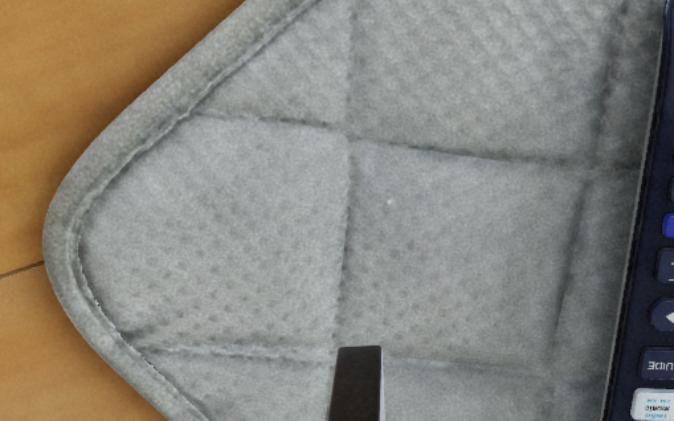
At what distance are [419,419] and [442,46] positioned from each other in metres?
0.09

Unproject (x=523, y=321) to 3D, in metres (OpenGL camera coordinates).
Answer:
(0.043, -0.025, -0.222)

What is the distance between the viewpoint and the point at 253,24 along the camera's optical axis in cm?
20.3

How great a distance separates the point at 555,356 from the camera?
22.7cm

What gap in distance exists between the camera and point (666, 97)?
18.5 centimetres

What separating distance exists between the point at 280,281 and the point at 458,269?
0.130ft

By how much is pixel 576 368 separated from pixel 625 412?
0.02 metres

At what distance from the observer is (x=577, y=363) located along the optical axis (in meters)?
0.23

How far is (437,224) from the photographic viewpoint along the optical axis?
0.21 meters

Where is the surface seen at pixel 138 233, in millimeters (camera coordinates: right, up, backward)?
(-43, -5, -216)

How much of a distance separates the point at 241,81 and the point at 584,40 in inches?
2.81

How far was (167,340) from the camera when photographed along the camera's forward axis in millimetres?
227

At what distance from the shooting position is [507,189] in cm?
21.2

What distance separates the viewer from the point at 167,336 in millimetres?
226

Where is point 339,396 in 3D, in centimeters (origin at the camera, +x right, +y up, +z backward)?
(0.0, -2.7, -14.3)

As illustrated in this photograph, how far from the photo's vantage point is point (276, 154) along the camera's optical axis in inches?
8.30
